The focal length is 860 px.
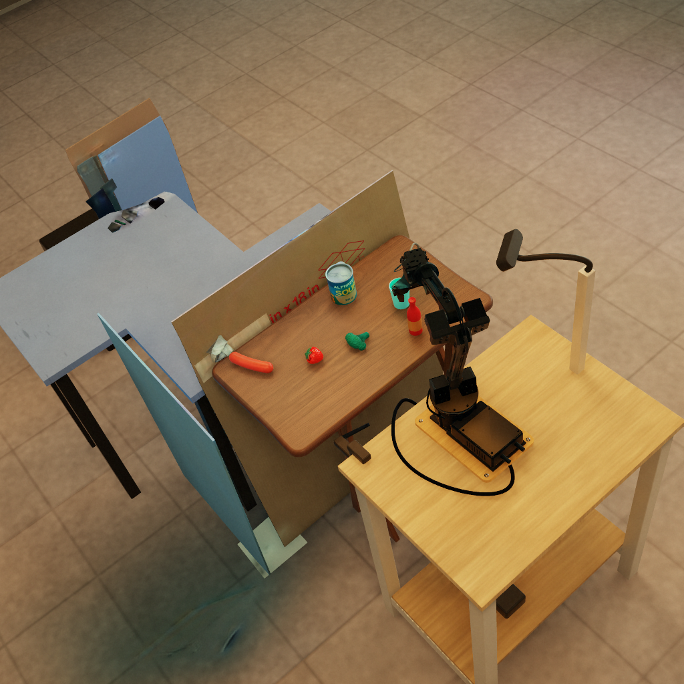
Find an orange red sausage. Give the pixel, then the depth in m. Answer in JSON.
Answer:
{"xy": [233, 357], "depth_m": 1.987}

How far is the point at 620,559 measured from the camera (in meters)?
2.224

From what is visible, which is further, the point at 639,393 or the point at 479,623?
the point at 639,393

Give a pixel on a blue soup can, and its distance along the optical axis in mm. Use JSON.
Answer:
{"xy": [344, 297], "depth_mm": 2056}

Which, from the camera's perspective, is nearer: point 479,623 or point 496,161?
point 479,623

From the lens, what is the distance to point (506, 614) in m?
2.074

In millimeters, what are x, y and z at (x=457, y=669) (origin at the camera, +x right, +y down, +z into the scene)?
(274, 780, 2049)

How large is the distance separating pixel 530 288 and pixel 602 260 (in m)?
0.280

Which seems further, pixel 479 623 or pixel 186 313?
pixel 186 313

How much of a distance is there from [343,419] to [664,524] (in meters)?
1.052

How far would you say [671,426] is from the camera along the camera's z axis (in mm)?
1736

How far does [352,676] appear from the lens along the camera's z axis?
2.200 meters

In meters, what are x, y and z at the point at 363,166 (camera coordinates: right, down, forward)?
(0.086, -0.718, 3.520)

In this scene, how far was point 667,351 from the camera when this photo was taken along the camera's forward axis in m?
2.711

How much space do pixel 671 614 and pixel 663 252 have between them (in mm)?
1312

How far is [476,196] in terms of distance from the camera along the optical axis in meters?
3.306

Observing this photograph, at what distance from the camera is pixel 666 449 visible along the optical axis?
1.806 meters

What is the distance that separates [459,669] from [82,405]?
117.3 centimetres

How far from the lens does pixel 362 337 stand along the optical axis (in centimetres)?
198.0
